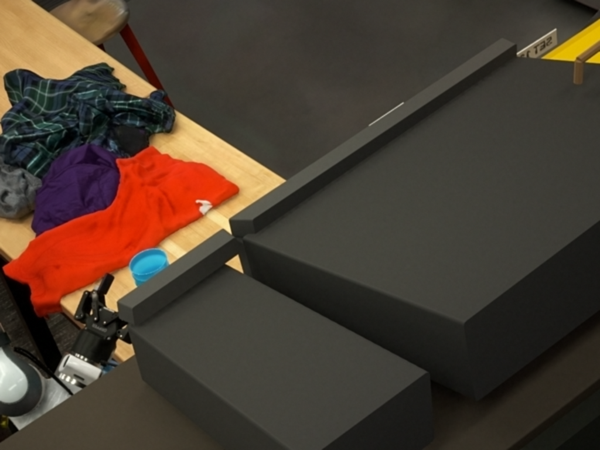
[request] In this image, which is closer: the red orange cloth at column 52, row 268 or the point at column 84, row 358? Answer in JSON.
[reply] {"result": "point at column 84, row 358"}
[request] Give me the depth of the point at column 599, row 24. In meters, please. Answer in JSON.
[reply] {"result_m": 1.74}
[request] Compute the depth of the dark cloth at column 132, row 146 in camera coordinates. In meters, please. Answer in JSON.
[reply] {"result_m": 3.52}
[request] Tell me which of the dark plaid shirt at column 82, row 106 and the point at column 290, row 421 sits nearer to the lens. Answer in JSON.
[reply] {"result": "point at column 290, row 421"}
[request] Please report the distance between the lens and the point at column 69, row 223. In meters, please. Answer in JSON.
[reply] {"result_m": 3.30}
